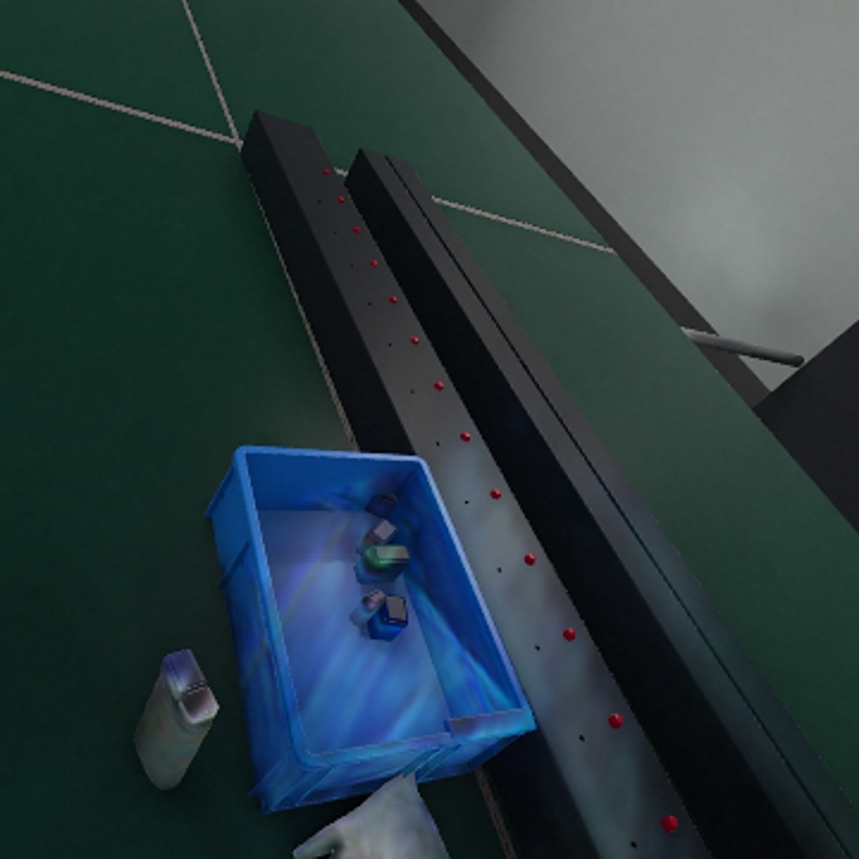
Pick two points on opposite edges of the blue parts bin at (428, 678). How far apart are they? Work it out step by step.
Physical span ≈ 13.8 cm
Edges: (231, 634), (479, 585)
Span in pixels = √((479 − 231)² + (634 − 585)²) = 253 px
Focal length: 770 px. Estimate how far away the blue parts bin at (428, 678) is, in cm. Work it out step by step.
Distance from the camera = focal length × physical span ÷ span in pixels = 770 × 13.8 ÷ 253 = 42.0 cm
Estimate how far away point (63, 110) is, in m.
0.748
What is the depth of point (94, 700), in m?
0.358
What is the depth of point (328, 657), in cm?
42.6
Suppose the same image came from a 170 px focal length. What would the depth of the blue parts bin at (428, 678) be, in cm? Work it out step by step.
Distance from the camera = focal length × physical span ÷ span in pixels = 170 × 13.8 ÷ 253 = 9.3 cm
